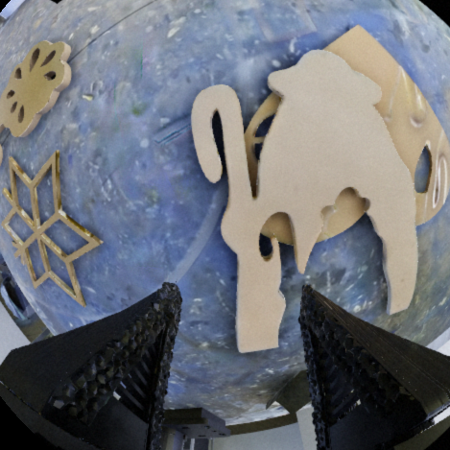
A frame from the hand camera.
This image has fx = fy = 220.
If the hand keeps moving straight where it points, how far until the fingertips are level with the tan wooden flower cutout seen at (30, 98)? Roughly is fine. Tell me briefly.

5 cm more.

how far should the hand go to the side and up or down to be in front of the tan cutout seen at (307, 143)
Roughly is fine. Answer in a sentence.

You'd go 4 cm to the right and 6 cm up.

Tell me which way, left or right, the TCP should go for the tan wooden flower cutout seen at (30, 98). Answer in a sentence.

I'm going with left.

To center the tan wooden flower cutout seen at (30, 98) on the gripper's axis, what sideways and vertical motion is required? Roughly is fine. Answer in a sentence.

To center the tan wooden flower cutout seen at (30, 98) on the tool axis, the gripper moves 18 cm to the left and 12 cm up.

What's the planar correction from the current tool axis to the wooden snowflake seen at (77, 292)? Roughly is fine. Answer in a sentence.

The sideways and vertical offset from the gripper's axis to the wooden snowflake seen at (77, 292) is 15 cm to the left and 5 cm down.

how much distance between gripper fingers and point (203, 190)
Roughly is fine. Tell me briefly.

Something like 7 cm.

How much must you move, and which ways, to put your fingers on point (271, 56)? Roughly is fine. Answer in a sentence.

Shift 2 cm to the right, 12 cm up and 7 cm forward.

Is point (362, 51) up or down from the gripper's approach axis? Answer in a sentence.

In the gripper's own frame, pointing straight at point (362, 51) requires the gripper to move up.

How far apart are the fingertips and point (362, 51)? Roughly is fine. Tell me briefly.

About 17 cm straight-line.

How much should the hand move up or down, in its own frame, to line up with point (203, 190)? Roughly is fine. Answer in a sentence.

The gripper's vertical error to point (203, 190), expressed in its own frame, is 3 cm up.

